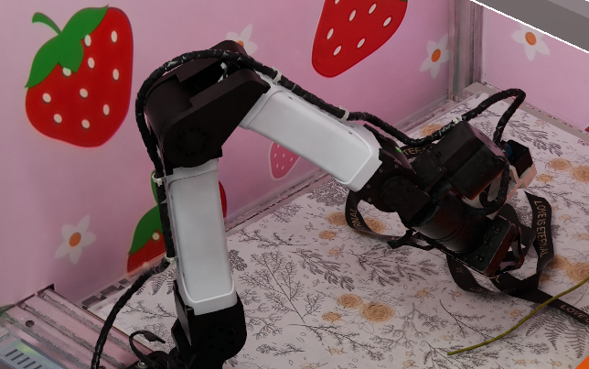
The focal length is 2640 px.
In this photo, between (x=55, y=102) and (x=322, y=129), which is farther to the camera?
(x=55, y=102)

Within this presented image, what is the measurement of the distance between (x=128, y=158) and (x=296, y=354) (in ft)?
1.098

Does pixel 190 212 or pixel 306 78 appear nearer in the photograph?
pixel 190 212

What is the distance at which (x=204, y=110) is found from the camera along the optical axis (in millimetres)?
2709

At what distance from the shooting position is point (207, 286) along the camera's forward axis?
2846 millimetres

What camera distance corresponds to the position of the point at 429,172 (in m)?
2.874

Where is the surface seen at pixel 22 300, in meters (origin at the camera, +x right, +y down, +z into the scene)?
(-0.327, 0.140, 3.169)

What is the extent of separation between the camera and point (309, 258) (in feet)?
10.622

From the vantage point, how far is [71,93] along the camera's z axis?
3090mm

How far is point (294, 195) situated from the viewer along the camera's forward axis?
335.7cm

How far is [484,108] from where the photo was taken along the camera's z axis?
289.9 centimetres

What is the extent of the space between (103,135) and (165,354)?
296 mm

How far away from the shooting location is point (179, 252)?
2.831m

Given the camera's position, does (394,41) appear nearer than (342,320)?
No

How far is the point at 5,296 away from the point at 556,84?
0.832m

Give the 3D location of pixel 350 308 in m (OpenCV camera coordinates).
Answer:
(0.067, 0.147, 3.149)

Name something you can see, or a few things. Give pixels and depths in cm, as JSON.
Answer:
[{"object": "black ribbon", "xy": [462, 276], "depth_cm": 319.6}]

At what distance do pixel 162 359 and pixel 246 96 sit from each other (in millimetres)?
412
